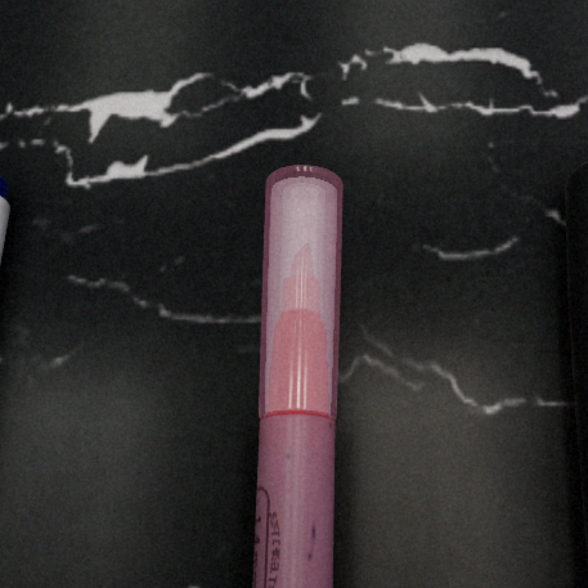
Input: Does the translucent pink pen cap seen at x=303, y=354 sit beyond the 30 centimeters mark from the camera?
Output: no
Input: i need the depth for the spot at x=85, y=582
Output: 12.4 centimeters
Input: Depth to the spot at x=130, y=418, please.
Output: 13.3 centimeters
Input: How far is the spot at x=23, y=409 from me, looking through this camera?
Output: 13.4 centimeters
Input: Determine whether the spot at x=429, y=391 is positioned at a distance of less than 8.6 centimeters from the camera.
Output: no
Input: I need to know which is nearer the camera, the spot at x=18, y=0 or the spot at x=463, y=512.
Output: the spot at x=463, y=512
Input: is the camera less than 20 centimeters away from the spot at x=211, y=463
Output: yes
